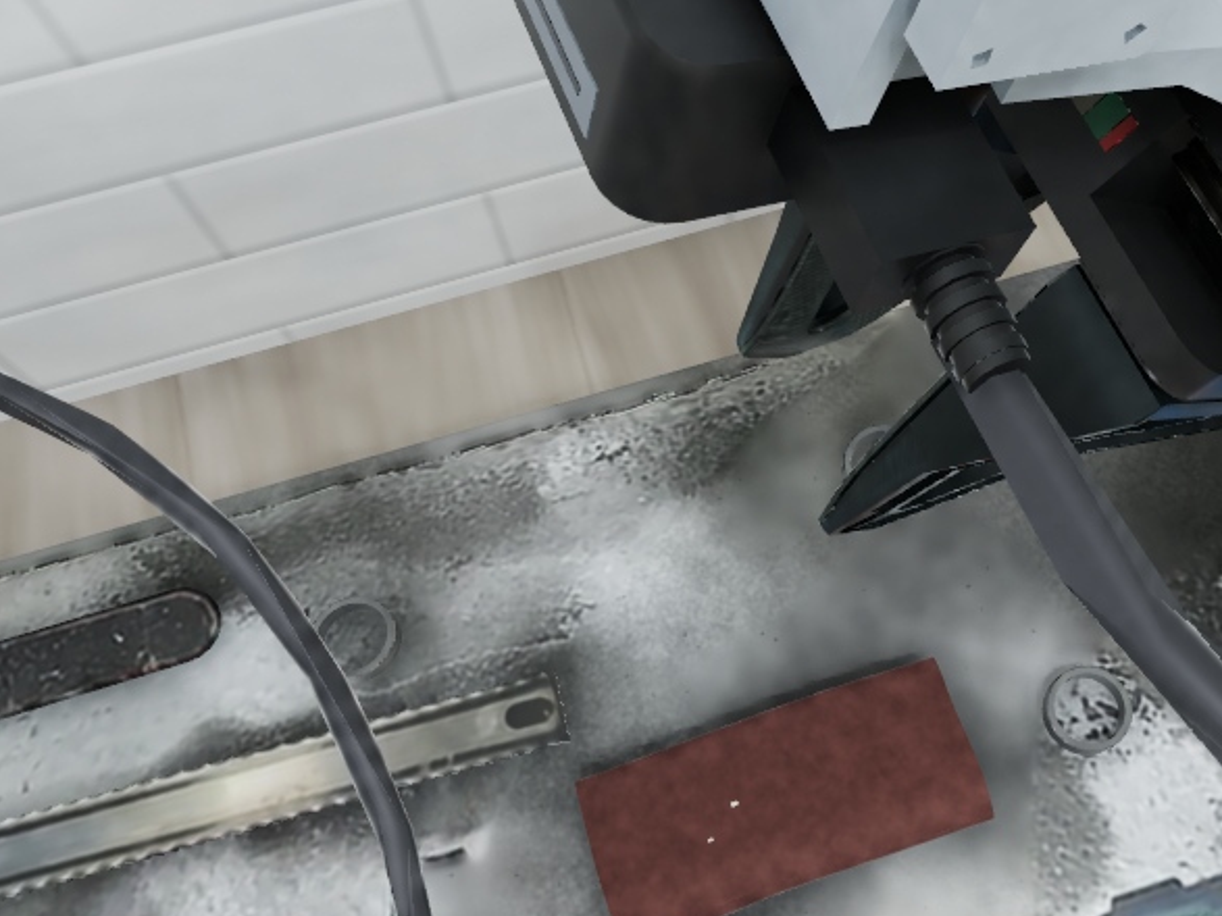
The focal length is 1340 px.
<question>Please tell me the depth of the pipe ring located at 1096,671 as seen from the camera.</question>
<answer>34.9 cm.</answer>
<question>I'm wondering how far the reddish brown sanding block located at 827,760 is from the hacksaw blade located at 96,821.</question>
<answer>18.2 cm.</answer>
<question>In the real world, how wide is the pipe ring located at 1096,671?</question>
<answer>2.2 cm.</answer>
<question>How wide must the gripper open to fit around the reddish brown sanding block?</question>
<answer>4.1 cm.</answer>
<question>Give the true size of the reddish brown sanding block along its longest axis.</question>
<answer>9.4 cm.</answer>
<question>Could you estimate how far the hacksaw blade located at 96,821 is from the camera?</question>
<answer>33.4 cm.</answer>
